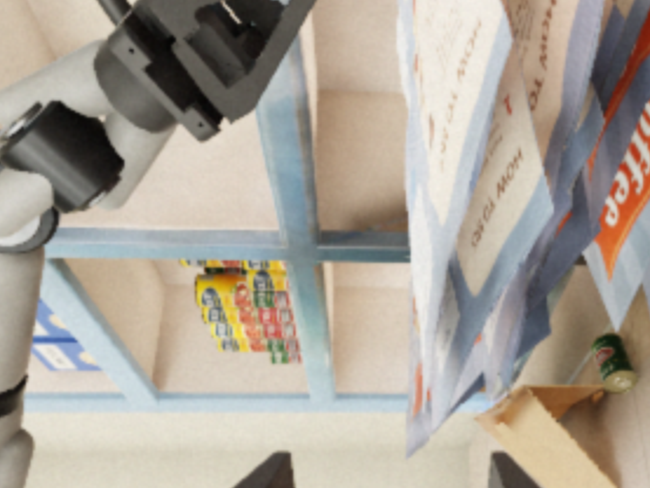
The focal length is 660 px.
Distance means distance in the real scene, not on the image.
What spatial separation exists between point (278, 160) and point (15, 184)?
357 millimetres

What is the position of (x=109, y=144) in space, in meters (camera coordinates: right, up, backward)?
(-0.124, 0.054, -0.428)

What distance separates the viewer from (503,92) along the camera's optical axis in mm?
158

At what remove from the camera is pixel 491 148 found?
16.1cm

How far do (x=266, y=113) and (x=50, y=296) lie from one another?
1.650ft

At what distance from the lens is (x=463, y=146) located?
153 millimetres

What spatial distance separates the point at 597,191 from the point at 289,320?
90.8cm

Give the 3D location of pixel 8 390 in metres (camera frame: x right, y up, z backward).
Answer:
(-0.231, -0.113, -0.515)

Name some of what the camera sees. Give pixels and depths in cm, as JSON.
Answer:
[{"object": "coffee sachet strip", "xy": [437, 29], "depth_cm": 17.0}, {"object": "small green sardine can", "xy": [611, 346], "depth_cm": 98.4}]

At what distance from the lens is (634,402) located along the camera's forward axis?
95.3 cm

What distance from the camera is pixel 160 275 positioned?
1469 millimetres

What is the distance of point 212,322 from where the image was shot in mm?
1106

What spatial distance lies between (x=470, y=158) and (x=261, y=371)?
4.159 ft

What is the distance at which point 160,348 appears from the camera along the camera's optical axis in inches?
55.76

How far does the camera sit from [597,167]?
203 millimetres
